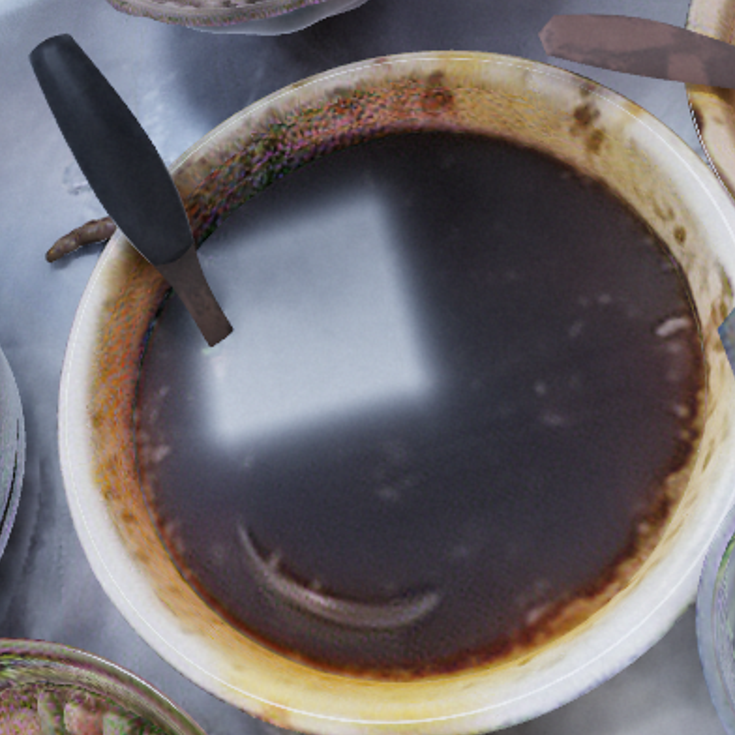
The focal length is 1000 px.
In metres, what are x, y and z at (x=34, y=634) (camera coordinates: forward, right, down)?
(0.386, -0.130, 0.104)

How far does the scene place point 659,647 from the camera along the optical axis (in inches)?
13.15

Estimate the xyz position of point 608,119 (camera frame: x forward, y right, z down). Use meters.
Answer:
(0.331, 0.079, -0.082)

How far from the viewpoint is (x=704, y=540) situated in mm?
277

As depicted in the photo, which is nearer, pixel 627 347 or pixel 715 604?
pixel 715 604

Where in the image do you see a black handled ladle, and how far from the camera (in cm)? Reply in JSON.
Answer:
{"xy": [85, 90], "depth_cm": 35.2}

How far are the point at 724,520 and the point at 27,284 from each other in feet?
1.038

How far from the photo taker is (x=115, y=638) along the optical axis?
0.378 m

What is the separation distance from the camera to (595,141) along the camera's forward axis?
13.36 inches

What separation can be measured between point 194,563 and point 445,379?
10.4 centimetres

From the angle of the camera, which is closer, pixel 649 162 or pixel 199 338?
pixel 649 162

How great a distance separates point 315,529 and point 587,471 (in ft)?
0.287

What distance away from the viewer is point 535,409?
0.325 meters

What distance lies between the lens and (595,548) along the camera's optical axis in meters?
0.306

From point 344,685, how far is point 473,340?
117 millimetres

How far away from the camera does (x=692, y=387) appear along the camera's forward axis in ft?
1.037

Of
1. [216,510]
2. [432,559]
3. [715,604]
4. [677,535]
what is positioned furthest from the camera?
[216,510]

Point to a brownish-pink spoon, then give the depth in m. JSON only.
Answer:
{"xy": [734, 66], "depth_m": 0.329}

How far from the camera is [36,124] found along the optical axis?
48.4 cm
